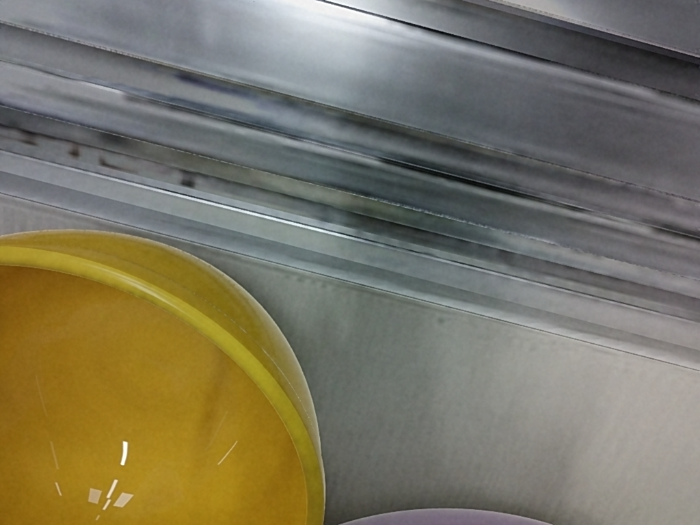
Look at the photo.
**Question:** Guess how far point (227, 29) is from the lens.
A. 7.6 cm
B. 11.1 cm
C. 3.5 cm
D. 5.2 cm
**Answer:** B

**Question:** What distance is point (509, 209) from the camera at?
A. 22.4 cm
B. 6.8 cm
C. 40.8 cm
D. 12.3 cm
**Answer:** D

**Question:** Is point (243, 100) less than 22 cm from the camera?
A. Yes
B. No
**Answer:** A

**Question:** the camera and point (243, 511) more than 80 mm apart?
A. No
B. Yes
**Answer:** B

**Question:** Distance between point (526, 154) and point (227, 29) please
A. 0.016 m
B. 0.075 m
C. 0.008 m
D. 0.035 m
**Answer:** B

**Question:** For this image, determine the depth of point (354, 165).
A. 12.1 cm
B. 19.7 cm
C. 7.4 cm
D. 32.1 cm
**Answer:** A

